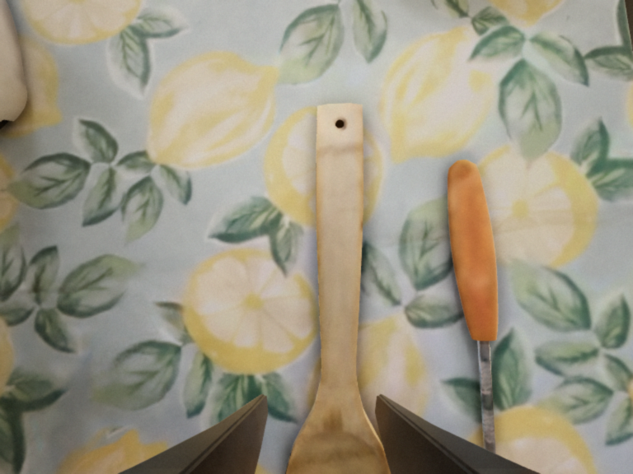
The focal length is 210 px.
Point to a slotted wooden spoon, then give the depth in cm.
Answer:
(339, 171), 11.8 cm

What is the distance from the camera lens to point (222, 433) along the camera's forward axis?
5.6cm

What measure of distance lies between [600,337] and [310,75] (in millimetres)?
231

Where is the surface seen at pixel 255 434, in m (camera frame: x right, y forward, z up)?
(-0.023, 0.078, -0.074)

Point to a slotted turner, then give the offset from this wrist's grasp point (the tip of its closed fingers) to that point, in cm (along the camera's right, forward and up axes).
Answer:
[461,200], offset (7.8, 1.9, 9.7)

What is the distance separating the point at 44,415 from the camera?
124 mm

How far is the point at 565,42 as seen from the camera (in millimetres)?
127

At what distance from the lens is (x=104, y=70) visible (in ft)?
0.429

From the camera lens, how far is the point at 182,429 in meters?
0.122

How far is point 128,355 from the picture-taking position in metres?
0.124

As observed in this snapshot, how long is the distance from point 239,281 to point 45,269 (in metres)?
0.117

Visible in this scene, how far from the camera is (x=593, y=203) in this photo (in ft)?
0.403

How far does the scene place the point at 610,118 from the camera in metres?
0.125

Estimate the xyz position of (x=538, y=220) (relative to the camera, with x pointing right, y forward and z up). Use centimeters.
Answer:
(13.1, 12.3, 1.0)

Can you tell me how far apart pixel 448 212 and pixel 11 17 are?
295 millimetres

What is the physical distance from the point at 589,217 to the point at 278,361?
0.662 ft
